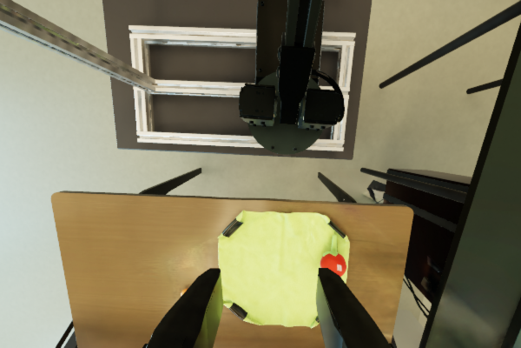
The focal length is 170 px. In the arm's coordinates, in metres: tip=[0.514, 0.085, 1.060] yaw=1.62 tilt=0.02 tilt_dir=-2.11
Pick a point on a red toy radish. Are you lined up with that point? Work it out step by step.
Red toy radish: at (326, 261)
Going straight down, the gripper lands at: (274, 159)
Gap right in the image ≈ 0.110 m
Gap up in the image ≈ -0.153 m
Image right, in the arm's axes = (cos(yaw), sin(yaw)) = (cos(1.62), sin(1.62)) = (-0.049, 0.999)
Image up, in the arm's axes = (-sin(yaw), cos(yaw)) = (-0.999, -0.049)
Move = gap right × image right + gap up × image up = 0.110 × (-0.049, 0.999) + (-0.153) × (-0.999, -0.049) = (0.147, 0.117) m
New position = tip + move = (0.514, 0.085) + (0.147, 0.117) = (0.661, 0.202) m
Distance to move = √(0.147² + 0.117²) = 0.188 m
Lined up (within 0.02 m)? 0.188 ≥ 0.02, so no
